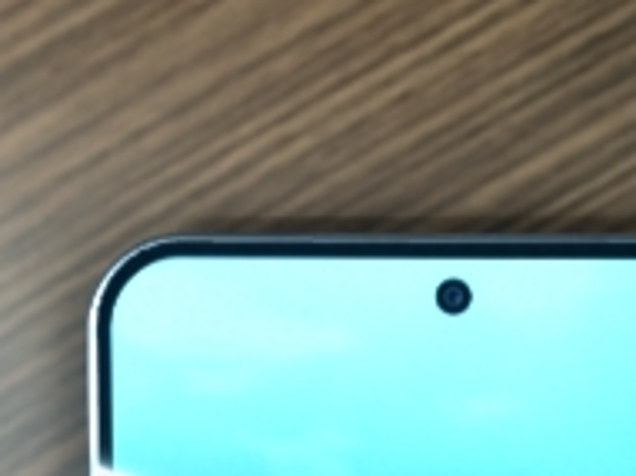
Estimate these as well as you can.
Guess how far the point at [14, 71] is from the lens. Tell me briefly. Around 4.5 inches.
Guess how far the point at [201, 201] is from the lens. Tell me briefly. Around 4.4 inches.
Guess how far the point at [318, 191] is from the lens. Tell me briefly. Around 4.3 inches.
Guess how far the point at [144, 218] is from the lens. Tell me briefly. Around 4.4 inches.
